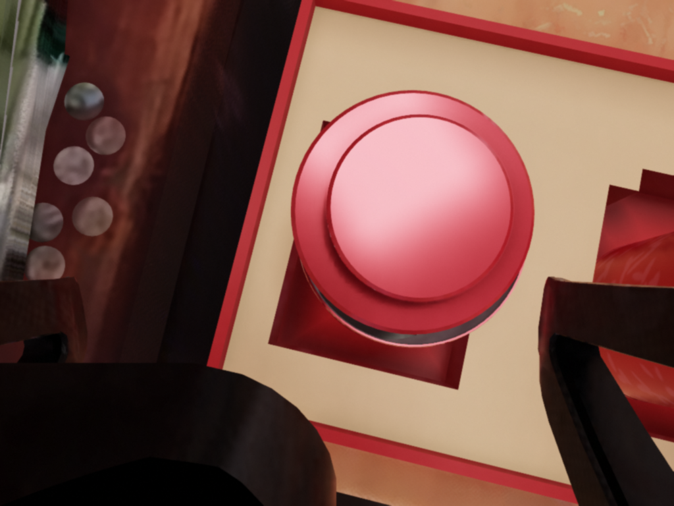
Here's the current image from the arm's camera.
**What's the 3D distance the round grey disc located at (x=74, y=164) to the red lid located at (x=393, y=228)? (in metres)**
0.234

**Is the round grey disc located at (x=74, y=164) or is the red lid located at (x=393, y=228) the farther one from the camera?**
round grey disc

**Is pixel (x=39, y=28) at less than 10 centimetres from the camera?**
No

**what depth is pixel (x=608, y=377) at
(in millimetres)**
90

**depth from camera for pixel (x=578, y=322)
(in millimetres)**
84

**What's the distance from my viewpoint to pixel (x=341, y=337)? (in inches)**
13.3

